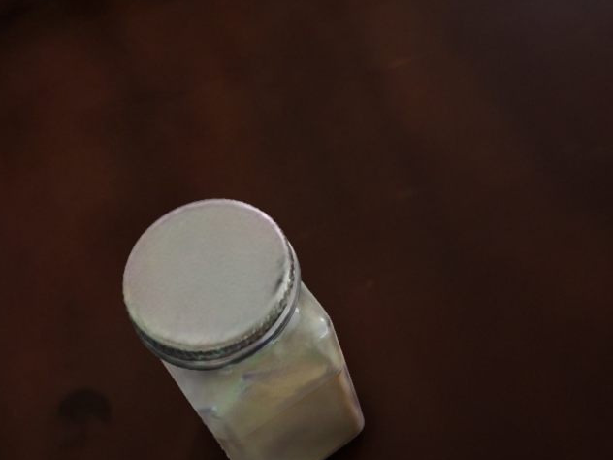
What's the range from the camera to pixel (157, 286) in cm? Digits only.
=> 25
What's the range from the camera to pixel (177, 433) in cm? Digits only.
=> 35
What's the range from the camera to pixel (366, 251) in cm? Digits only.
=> 37
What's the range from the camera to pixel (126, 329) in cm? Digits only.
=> 37
